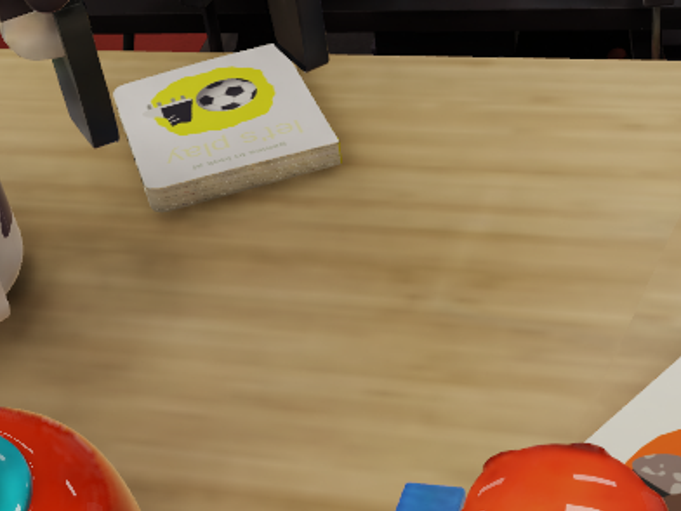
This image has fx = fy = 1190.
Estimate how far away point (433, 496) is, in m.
0.282
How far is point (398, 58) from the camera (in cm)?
61.0
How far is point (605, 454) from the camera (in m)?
0.144
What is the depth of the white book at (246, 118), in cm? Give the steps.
Physical size ≈ 9.0 cm
Edge pixels: (132, 151), (314, 100)
Apparent size = sqrt((314 - 132)^2 + (151 - 100)^2) = 189 px
Distance = focal length * physical size / apparent size = 1190 * 9.0 / 189 = 56.7 cm
